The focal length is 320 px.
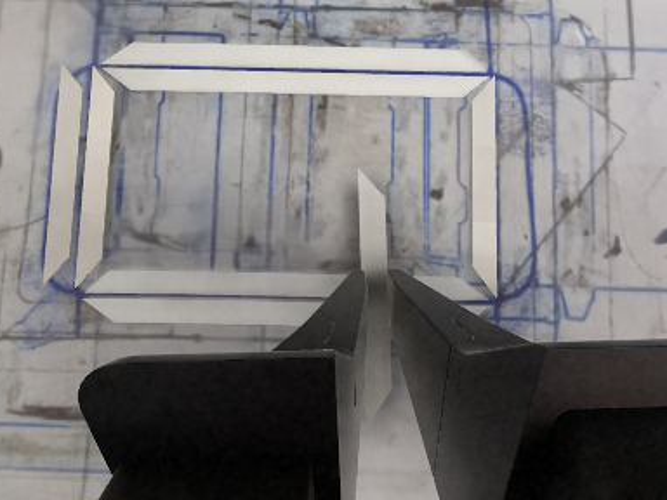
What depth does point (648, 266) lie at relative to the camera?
0.121 m

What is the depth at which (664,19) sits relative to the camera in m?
0.128

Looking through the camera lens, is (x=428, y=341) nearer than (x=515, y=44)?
Yes

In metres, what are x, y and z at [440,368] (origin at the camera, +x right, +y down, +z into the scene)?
(0.021, 0.024, 0.063)

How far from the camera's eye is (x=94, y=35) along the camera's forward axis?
5.44 inches

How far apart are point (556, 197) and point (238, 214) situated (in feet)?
0.413

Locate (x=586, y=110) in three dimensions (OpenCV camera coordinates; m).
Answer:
(0.103, -0.057, 0.126)

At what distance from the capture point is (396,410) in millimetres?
122

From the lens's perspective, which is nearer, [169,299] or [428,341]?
[428,341]

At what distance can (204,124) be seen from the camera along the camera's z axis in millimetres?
133

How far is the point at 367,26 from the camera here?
133 mm

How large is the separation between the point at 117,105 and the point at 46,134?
1.19 inches

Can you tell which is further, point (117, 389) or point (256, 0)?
point (256, 0)

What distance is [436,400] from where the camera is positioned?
0.066 meters

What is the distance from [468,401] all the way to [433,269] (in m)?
0.076

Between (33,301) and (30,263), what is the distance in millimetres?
15

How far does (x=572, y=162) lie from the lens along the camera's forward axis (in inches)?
4.93

